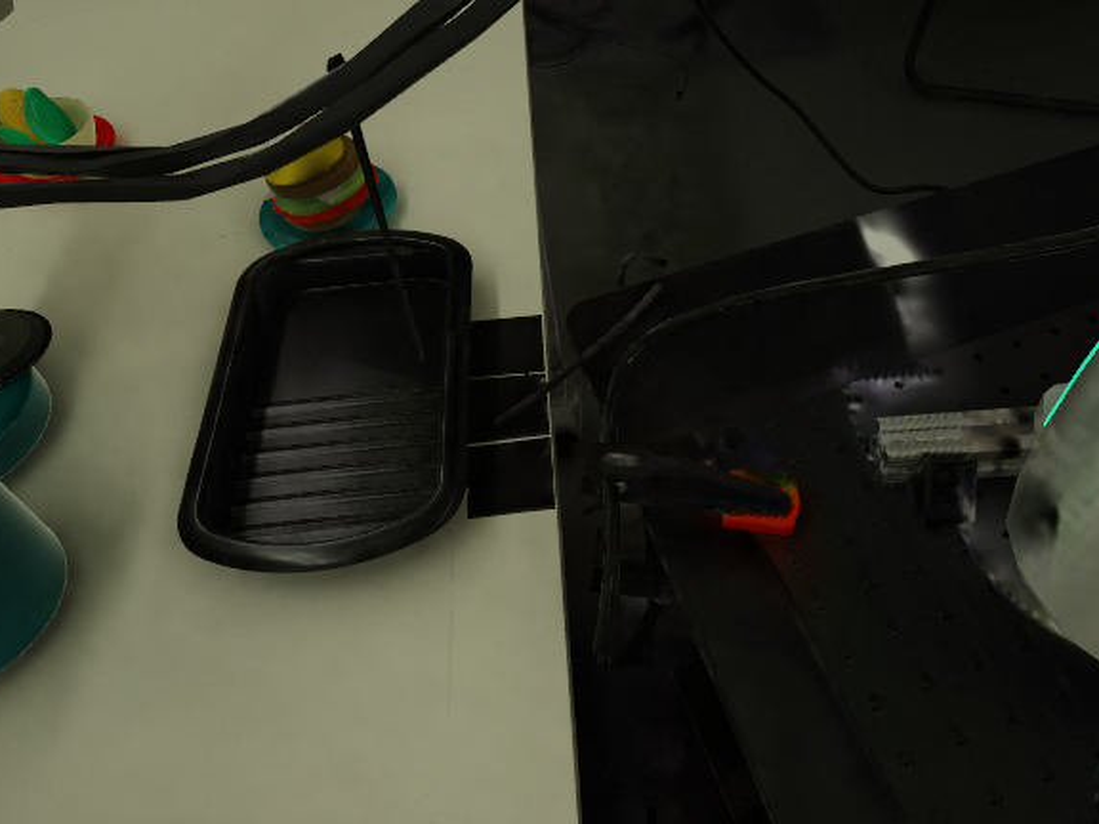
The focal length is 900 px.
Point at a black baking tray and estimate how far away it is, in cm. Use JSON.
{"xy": [304, 372], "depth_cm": 57.0}
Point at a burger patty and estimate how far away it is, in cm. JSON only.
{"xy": [304, 189], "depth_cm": 61.8}
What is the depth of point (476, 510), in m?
0.504
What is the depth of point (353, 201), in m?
0.639
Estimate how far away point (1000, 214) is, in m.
0.590
